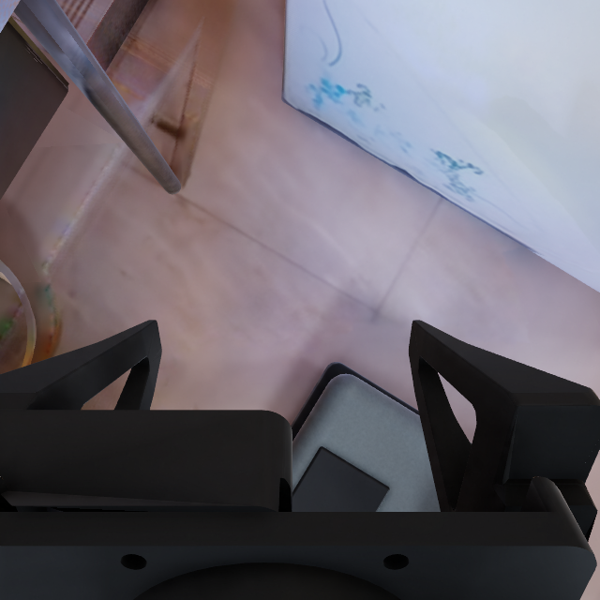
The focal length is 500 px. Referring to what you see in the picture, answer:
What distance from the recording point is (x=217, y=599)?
72 mm

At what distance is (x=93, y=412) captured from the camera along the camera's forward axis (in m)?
0.097

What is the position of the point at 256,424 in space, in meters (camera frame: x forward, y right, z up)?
(0.094, -0.008, -0.023)

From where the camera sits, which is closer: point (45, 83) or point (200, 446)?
point (200, 446)

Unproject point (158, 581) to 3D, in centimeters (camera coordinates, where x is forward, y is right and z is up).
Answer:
(7.9, -2.2, -4.4)

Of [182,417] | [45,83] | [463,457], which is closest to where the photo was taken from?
[182,417]

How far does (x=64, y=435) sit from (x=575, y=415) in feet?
0.326

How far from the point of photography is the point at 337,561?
3.00 inches

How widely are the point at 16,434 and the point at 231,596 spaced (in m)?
0.051

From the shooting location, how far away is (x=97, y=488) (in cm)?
8.5

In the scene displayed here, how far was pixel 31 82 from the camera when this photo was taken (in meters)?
0.526

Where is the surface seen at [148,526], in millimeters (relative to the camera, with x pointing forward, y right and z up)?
(77, -23, -35)

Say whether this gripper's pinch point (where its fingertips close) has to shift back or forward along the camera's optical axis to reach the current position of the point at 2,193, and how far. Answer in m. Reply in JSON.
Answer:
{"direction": "forward", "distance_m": 0.402}

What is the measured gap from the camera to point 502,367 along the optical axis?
0.387 ft

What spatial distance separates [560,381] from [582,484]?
0.075ft

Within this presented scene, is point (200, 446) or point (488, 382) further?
point (488, 382)

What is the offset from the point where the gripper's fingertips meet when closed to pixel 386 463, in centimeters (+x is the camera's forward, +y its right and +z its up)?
(73.3, 16.4, -28.6)

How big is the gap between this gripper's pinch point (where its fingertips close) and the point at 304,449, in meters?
0.777

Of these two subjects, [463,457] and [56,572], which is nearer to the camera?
[56,572]

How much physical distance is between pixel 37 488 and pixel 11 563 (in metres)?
0.013

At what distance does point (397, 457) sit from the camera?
2.997ft

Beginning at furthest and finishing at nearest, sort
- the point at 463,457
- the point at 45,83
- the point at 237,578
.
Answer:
the point at 45,83 → the point at 463,457 → the point at 237,578

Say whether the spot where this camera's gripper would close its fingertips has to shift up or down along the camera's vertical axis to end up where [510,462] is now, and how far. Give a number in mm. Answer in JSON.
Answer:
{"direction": "down", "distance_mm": 22}

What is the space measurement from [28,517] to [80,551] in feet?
0.036

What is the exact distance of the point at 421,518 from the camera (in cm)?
7.8

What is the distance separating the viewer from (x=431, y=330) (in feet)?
0.515
